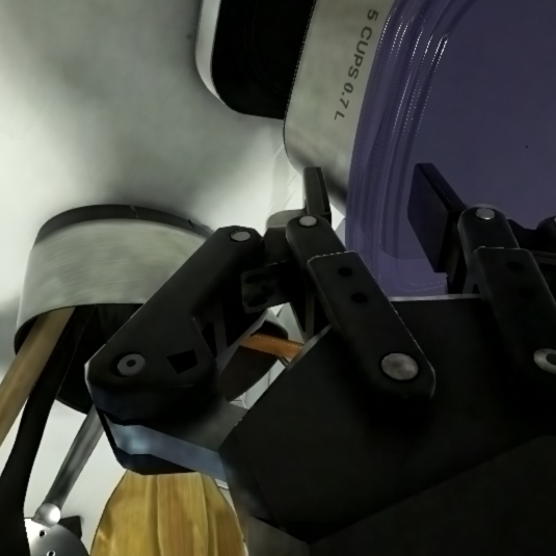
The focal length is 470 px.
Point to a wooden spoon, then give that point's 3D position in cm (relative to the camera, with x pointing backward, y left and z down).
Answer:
(188,501), at (-33.8, 6.4, 16.0)

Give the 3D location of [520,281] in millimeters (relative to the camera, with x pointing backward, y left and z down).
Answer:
(-94, -49, 1)

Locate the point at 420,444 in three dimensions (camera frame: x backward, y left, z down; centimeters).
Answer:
(-7.3, -2.2, 2.6)

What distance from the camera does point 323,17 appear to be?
0.21 metres

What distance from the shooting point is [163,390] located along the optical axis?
0.267 ft

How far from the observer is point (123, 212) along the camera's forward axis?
0.40m

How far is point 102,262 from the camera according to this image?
0.33 metres

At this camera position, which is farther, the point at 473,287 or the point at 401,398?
the point at 473,287

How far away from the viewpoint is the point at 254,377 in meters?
0.43

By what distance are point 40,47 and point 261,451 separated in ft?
1.16

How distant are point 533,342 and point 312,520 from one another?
0.156ft

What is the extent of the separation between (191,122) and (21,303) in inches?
7.87

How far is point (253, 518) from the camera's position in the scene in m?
0.07

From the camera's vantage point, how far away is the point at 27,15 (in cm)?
31.0

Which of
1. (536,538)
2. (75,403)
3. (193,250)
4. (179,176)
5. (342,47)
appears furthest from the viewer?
(179,176)

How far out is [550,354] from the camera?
7.7 centimetres

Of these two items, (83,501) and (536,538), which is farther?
(83,501)
